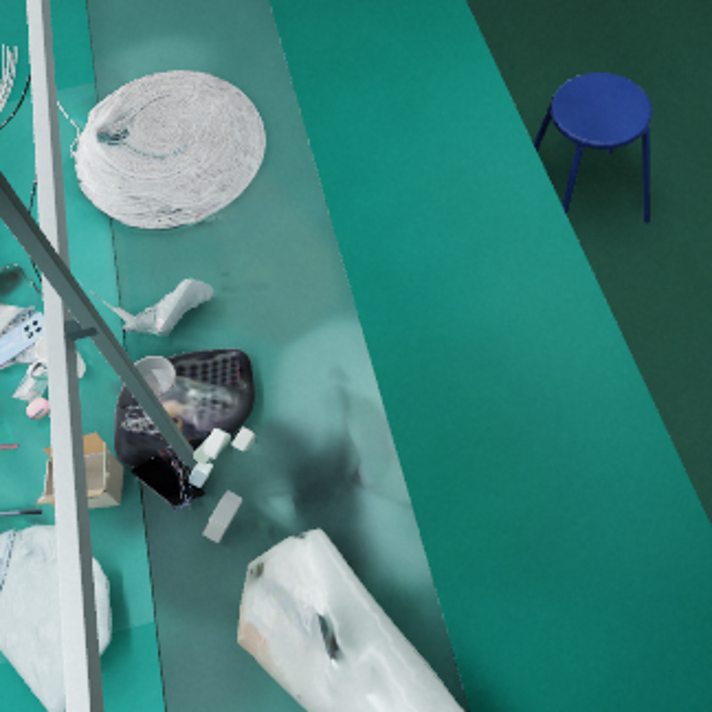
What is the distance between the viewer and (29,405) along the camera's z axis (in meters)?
2.053

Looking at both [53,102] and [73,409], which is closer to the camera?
[73,409]

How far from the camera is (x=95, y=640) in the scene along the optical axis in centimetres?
116.3

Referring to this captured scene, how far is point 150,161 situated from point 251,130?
0.944 ft

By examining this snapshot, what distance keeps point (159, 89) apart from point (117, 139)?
0.212 meters

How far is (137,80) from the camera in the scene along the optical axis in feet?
8.404

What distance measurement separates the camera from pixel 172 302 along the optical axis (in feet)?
6.752

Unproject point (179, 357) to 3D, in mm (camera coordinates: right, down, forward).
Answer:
(-424, -1, 2058)

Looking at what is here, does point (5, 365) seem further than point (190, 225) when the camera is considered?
No

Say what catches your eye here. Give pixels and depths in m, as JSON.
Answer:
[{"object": "silver bag", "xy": [187, 297], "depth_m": 2.086}]

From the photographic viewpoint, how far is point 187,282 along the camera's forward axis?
208.3cm

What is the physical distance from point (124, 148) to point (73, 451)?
1.300 m

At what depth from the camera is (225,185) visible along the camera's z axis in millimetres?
2310

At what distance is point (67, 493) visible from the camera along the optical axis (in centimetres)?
122.6

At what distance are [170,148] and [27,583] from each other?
3.814ft

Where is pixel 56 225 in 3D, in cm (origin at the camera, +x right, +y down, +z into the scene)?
(-50.6, -22.0, 145.7)

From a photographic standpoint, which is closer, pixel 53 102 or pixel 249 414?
pixel 53 102

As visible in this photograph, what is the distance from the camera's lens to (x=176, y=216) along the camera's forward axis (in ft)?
7.484
